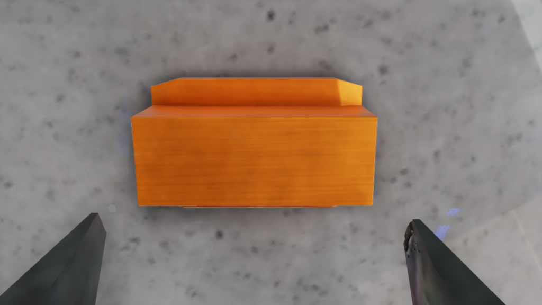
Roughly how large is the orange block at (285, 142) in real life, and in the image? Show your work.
Physical size ≈ 6.0 cm
Edge pixels: (132, 142), (376, 142)
Size in pixels = 376 − 132 = 244 px
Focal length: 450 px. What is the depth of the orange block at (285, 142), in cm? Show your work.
Distance = focal length × physical size / size in pixels = 450 × 6.0 / 244 = 11.1 cm
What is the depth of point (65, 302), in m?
0.088
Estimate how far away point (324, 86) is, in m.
0.124
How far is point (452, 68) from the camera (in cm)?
12.9
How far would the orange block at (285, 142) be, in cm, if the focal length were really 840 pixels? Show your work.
Distance = focal length × physical size / size in pixels = 840 × 6.0 / 244 = 20.7 cm
